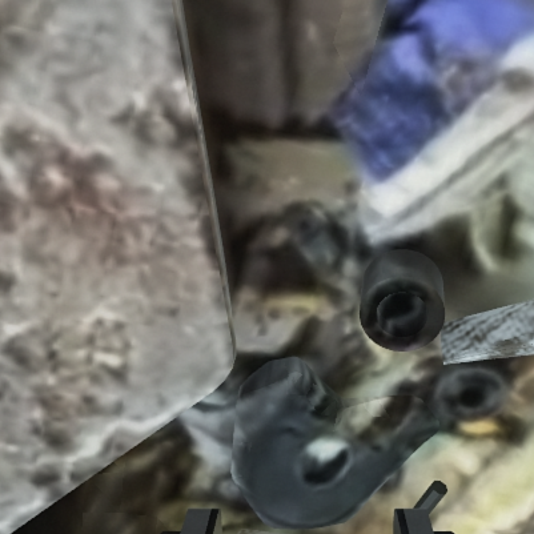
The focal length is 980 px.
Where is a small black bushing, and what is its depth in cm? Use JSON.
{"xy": [409, 308], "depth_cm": 28.6}
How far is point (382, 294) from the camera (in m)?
0.277
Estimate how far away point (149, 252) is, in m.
0.235
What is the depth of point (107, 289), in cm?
23.9
